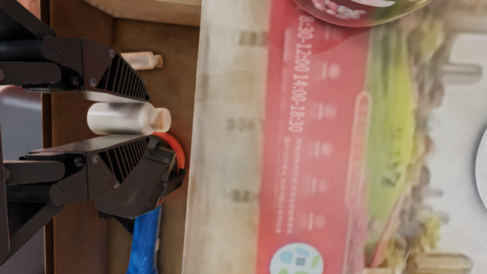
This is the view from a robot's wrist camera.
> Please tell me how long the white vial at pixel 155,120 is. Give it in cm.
5.1 centimetres
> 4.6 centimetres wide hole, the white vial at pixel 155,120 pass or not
yep
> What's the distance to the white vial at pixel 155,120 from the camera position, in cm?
16.9 centimetres
